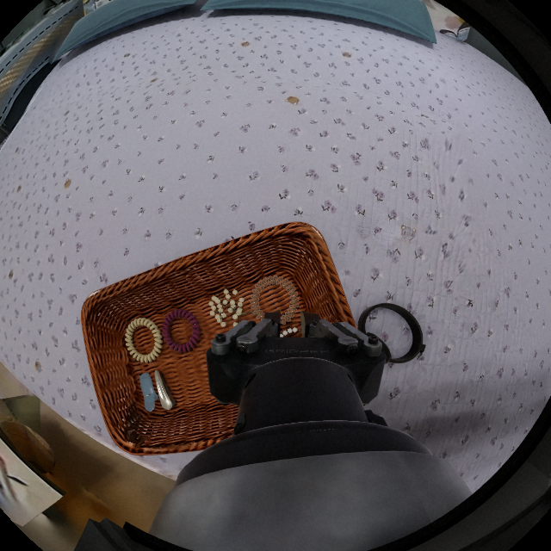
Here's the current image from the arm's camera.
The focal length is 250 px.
Operator: What depth would a depth sensor at the camera report for the light blue hair clip at (144, 379) (mm)? Digits only.
Robot: 256
Operator: Camera-to-clear coil hair tie at (283, 320) range (mm)? Digits only.
Robot: 265
Operator: Estimate the camera's range to the purple coil hair tie at (175, 312). I need it in mm. Digits only.
Robot: 270
Operator: Determine whether pixel (325, 334) or the cream coil hair tie at (128, 338) is closer to the camera.
Robot: pixel (325, 334)
Operator: is the black wristwatch at (417, 331) more distant from the lens than pixel (241, 426)
Reply YES or NO.
Robot: YES
